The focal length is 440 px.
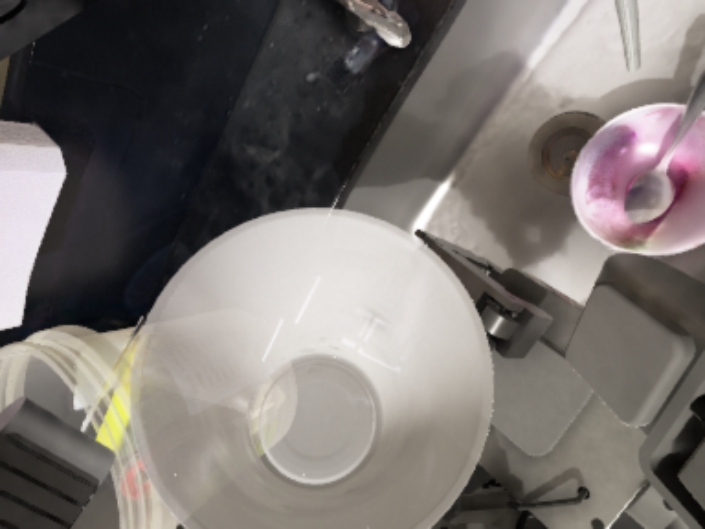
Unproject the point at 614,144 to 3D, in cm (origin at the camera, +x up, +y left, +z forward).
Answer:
(11.3, -24.5, 40.5)

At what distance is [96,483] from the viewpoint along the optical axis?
0.094 metres

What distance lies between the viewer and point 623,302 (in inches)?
2.73

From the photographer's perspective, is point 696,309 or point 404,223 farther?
point 404,223

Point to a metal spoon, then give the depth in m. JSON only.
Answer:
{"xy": [647, 188], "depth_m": 0.401}

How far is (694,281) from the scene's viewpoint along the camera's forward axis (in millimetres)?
73

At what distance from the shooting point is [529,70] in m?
0.446

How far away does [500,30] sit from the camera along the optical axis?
0.400 meters

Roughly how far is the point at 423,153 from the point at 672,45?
239mm

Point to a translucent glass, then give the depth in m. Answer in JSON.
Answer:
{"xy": [331, 329], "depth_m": 0.177}

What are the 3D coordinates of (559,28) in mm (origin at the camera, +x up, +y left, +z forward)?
(232, -203, 428)

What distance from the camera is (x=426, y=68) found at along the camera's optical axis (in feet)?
1.172

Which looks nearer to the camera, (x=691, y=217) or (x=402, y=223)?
(x=691, y=217)

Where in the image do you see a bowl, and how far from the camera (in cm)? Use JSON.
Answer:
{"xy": [693, 223], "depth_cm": 37.8}

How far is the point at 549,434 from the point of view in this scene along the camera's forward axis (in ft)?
0.674

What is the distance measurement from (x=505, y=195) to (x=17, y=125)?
1.375 feet

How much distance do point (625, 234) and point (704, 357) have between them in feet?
1.331

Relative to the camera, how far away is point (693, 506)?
6.5cm

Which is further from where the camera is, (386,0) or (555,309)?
(386,0)

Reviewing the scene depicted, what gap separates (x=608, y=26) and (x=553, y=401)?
38.2 cm
